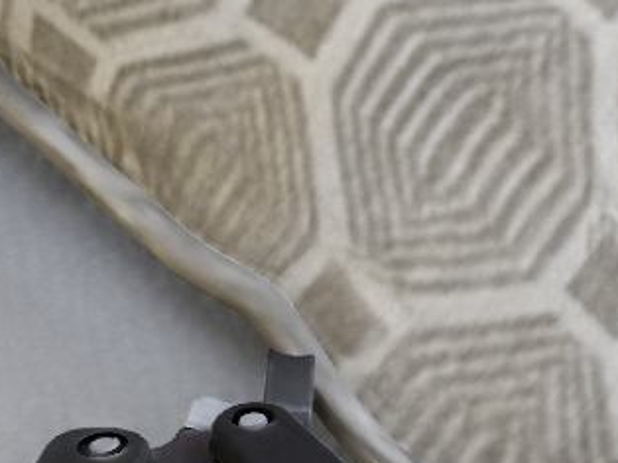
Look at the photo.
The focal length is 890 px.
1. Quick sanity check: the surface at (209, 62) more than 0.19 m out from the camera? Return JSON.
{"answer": false}
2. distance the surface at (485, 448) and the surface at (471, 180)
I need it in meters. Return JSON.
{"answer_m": 0.044}
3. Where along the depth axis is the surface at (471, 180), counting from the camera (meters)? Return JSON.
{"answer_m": 0.136}
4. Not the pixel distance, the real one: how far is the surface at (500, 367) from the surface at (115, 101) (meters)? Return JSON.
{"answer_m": 0.076}
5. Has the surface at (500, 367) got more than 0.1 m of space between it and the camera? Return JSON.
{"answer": true}
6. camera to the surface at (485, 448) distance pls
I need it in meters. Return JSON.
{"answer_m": 0.145}
